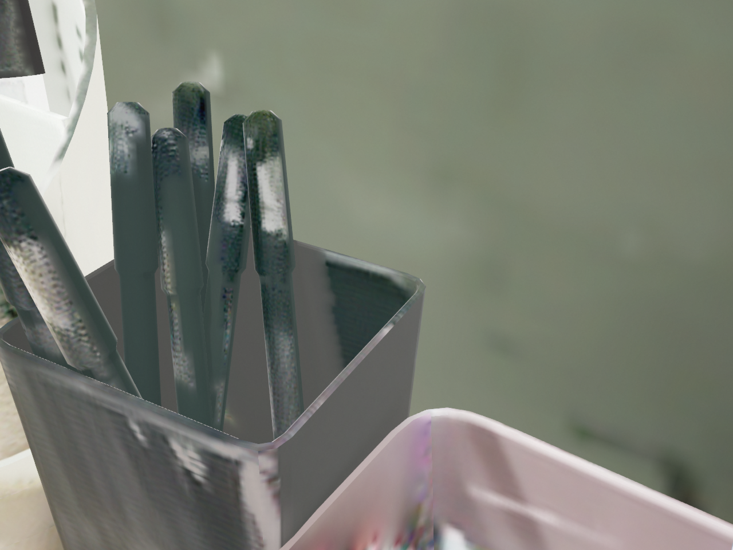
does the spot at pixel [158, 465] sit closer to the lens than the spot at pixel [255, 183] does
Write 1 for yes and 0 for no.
1
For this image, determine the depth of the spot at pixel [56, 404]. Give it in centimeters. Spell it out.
nineteen centimetres
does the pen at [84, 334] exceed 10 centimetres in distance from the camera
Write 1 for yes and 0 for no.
1
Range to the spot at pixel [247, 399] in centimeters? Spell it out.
twenty-seven centimetres
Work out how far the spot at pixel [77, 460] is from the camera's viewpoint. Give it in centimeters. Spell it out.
nineteen centimetres
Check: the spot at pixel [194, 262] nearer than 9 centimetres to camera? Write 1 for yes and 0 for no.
0
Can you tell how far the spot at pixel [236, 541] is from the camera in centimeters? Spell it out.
eighteen centimetres
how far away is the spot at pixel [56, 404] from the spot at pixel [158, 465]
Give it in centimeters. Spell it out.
three centimetres
